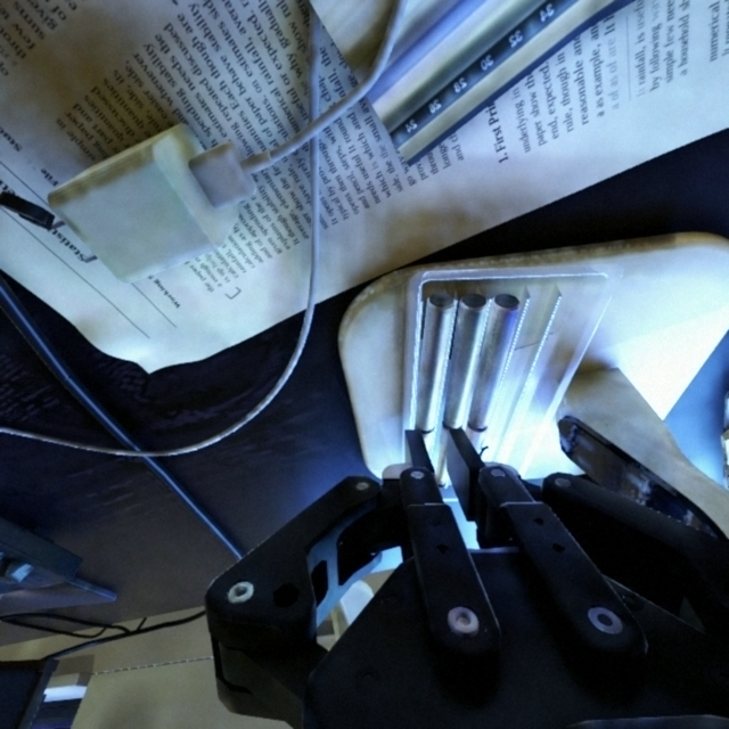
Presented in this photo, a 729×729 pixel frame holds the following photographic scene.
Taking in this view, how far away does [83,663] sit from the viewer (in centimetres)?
70.2

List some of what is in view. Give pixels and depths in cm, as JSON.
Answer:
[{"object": "white charging cable", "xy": [219, 162], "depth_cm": 10.5}, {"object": "white charger block", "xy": [130, 194], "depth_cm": 10.0}, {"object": "dark cable", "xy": [71, 381], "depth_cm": 18.4}]

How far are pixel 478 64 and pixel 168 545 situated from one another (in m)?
0.42

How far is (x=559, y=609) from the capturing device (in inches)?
2.80

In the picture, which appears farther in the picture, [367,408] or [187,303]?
[367,408]

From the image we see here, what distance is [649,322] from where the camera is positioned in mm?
163

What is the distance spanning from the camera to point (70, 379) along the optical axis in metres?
0.18

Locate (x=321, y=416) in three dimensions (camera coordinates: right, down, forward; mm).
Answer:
(-26, 31, 223)

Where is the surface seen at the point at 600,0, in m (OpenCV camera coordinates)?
(0.057, -0.088, 0.090)

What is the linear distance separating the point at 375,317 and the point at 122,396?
15.3cm

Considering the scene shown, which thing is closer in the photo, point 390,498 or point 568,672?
point 568,672

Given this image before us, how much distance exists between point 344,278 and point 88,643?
643mm

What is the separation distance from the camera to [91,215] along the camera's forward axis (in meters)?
0.10

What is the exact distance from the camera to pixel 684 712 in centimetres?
5.8

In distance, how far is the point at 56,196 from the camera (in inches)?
4.01

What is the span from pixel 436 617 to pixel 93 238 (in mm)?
131

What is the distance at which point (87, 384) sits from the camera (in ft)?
0.66

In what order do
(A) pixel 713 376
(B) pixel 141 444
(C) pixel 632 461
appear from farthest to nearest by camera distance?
(B) pixel 141 444 → (A) pixel 713 376 → (C) pixel 632 461
